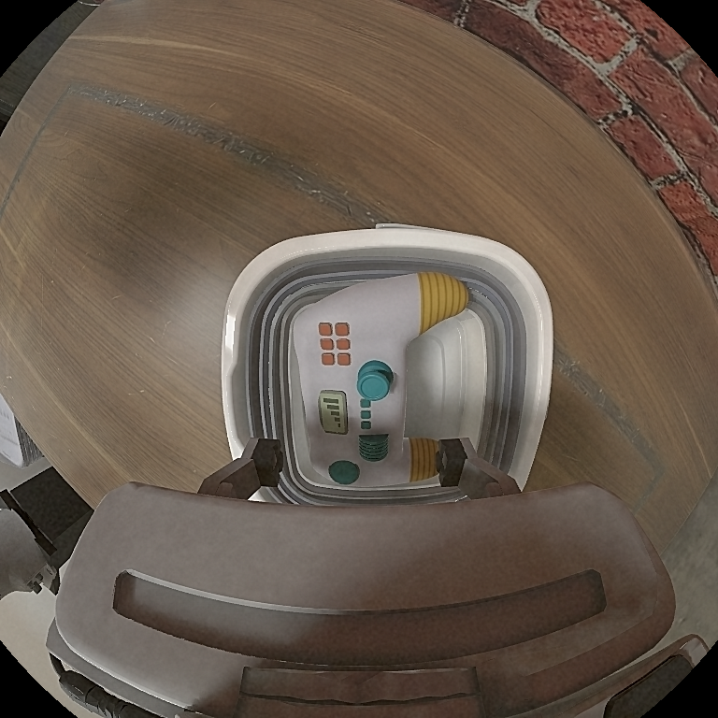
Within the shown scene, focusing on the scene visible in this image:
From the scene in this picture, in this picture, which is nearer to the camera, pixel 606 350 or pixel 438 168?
pixel 438 168

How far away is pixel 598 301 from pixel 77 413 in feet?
1.897

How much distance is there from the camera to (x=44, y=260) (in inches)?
9.17

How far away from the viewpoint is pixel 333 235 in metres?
0.190

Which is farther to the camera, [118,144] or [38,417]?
[38,417]

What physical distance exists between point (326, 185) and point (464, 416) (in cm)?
22.3

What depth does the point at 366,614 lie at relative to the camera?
0.062m

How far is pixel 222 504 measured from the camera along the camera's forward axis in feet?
0.300

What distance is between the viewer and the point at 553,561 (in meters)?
0.067

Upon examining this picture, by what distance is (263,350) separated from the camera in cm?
21.0

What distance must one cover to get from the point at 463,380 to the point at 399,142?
0.211m

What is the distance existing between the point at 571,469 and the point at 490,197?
28.3 cm

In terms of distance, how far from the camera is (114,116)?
0.209m

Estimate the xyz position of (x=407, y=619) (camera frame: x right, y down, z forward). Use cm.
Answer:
(1.2, 6.6, 6.0)

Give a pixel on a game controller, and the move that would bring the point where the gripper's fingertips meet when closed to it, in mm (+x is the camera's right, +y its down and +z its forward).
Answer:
(360, 409), offset (1, -14, 39)

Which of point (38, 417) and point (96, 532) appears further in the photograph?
point (38, 417)

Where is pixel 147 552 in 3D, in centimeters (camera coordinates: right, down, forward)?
(-6.5, 6.0, 6.8)

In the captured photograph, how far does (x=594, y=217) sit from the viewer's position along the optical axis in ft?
0.753
